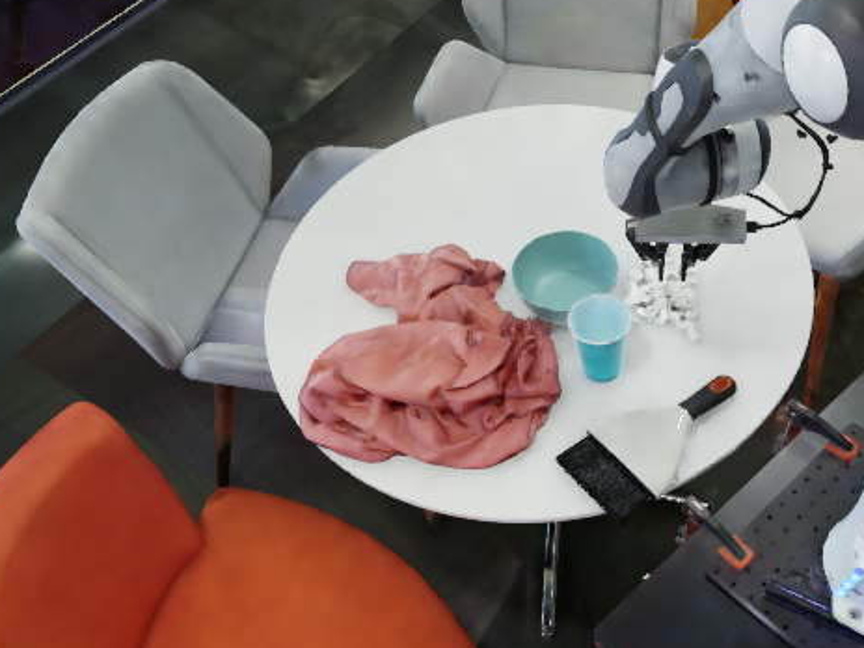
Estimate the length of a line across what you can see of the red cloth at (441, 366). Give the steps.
Actual size ≈ 32.5 cm
Opposite edges: (354, 332), (551, 410)
Size in the image = sqrt((551 - 354)^2 + (410 - 332)^2) = 212 px
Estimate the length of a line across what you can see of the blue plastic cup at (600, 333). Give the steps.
Actual size ≈ 13.6 cm
Opposite edges: (600, 294), (600, 383)
Size in the image = 383 - 294 = 89 px
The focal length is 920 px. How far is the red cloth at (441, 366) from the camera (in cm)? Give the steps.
Distance = focal length * actual size / size in the image = 920 * 32.5 / 212 = 141.0 cm
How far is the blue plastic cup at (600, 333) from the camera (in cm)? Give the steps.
Distance = focal length * actual size / size in the image = 920 * 13.6 / 89 = 140.6 cm
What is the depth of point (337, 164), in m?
1.982
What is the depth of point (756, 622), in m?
1.078
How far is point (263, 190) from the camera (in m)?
2.050
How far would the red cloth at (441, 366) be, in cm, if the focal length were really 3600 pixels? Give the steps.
Distance = focal length * actual size / size in the image = 3600 * 32.5 / 212 = 551.9 cm
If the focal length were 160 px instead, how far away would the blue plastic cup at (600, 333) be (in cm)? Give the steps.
Distance = focal length * actual size / size in the image = 160 * 13.6 / 89 = 24.4 cm
